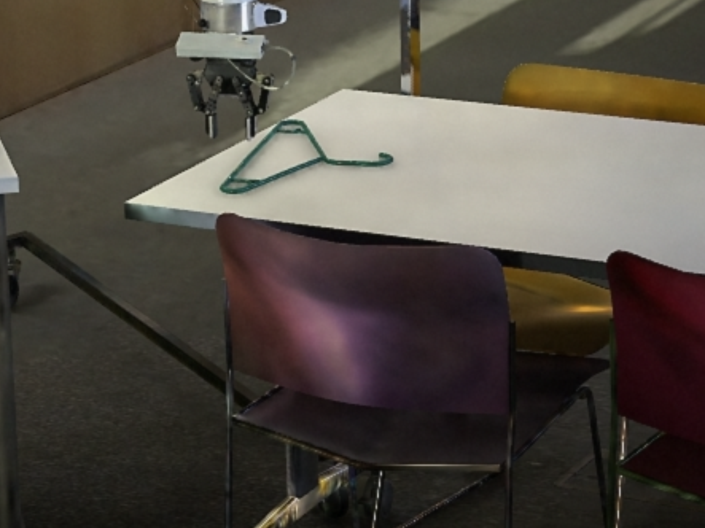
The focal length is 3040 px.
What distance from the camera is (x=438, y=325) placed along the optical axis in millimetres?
4354

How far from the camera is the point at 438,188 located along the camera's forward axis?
15.280 feet

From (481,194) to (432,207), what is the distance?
0.324ft

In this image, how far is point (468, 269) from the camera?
4300 mm

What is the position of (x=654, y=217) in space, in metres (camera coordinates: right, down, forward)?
(0.446, -0.069, 4.489)

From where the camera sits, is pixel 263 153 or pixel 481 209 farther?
pixel 263 153

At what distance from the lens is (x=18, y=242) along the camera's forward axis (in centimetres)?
646.0

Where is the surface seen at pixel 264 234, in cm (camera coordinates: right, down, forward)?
(-12.7, -4.3, 441.7)

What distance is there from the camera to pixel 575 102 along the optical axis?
5292 millimetres

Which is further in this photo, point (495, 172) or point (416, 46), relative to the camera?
point (416, 46)

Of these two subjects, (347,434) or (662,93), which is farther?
(662,93)

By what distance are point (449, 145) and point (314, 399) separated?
495 mm

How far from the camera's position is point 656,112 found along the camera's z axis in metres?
5.224

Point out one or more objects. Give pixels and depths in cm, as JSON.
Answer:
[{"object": "green hanger", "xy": [225, 186], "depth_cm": 466.9}, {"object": "purple chair", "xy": [368, 366], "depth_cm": 440.5}]

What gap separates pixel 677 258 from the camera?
14.090ft

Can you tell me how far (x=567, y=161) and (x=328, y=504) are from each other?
875mm

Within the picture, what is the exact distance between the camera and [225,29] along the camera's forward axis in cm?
461.0

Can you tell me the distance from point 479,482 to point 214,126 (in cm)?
106.1
